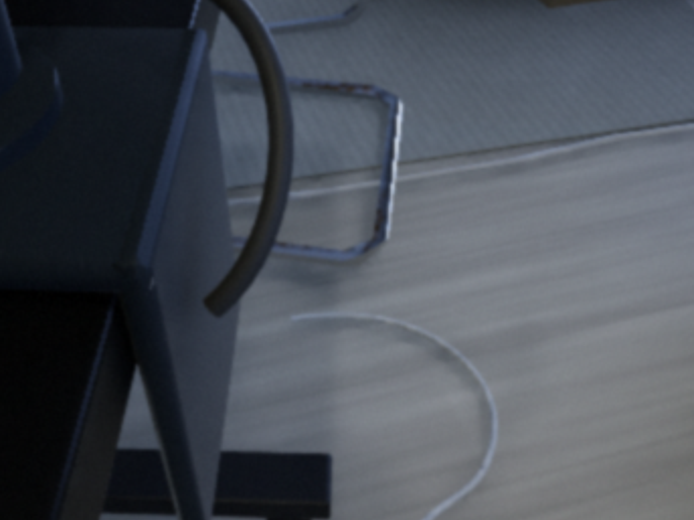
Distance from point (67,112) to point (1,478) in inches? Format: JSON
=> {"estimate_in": 2.7}
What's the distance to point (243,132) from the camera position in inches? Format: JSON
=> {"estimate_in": 56.8}
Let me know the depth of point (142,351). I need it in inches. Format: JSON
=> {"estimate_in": 5.4}
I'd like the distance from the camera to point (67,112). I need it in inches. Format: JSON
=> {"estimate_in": 6.0}
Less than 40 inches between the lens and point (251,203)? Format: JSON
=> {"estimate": false}
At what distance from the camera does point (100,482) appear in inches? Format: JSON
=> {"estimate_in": 5.0}
